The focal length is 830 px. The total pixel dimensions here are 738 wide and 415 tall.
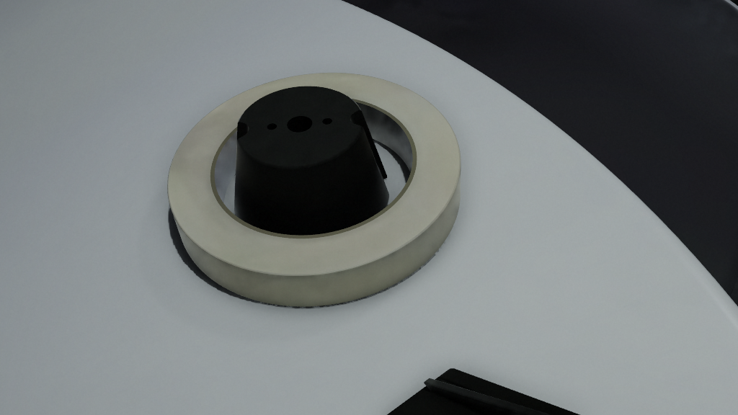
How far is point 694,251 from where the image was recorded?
675mm

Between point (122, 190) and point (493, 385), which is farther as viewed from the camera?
point (122, 190)

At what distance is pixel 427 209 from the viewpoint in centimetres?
29.9

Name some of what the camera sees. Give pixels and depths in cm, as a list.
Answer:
- cream white masking tape (245, 260): 28.8 cm

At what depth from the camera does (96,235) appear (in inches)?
12.92

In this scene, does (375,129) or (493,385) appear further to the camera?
(375,129)

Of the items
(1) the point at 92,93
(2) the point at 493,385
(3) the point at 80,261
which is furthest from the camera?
(1) the point at 92,93

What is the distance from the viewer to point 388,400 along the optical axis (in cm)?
26.7

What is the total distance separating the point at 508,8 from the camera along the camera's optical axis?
2.935 ft

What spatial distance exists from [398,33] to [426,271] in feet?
0.50

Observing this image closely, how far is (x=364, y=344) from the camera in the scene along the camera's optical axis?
283 millimetres

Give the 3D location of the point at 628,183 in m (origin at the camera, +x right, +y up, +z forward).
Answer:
(0.223, 0.021, 0.717)

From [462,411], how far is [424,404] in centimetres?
1.7

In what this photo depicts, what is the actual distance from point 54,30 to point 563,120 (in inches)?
18.82

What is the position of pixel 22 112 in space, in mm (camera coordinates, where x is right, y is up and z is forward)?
(-161, 44, 387)

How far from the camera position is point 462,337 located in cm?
28.2

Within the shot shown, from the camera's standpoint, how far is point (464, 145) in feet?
1.14
